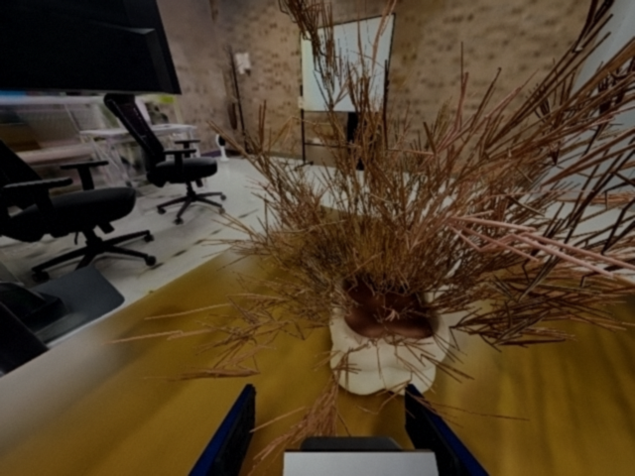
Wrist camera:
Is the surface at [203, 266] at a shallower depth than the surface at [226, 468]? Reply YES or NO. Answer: NO
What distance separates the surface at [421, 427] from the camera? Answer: 0.114 metres
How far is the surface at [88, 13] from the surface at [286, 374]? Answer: 0.658 metres
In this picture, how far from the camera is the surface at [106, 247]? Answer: 1.532 metres
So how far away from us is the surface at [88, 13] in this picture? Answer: 0.392 metres
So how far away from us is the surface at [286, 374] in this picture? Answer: 0.228 metres
